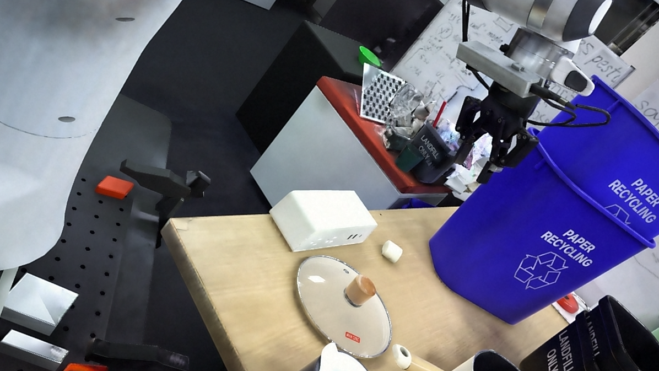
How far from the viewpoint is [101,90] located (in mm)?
382

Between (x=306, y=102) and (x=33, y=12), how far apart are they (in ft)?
5.647

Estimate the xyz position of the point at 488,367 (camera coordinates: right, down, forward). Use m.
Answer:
(0.242, 0.277, 0.804)

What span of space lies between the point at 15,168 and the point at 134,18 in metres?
0.162

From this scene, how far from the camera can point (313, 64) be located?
224.5 centimetres

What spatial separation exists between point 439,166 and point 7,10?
1562 millimetres

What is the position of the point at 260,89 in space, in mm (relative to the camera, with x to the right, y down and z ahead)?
(-316, -444, 2433)

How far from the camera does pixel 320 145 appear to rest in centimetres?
198.3

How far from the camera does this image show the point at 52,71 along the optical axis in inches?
13.71

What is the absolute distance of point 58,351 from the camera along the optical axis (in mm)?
463

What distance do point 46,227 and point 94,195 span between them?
17.6 cm

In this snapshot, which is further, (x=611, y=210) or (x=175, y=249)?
(x=611, y=210)

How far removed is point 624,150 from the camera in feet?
2.709

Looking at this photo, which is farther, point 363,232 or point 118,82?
point 363,232

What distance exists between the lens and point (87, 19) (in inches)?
12.39

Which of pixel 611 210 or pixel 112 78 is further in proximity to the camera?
pixel 611 210

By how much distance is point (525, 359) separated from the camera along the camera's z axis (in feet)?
3.090
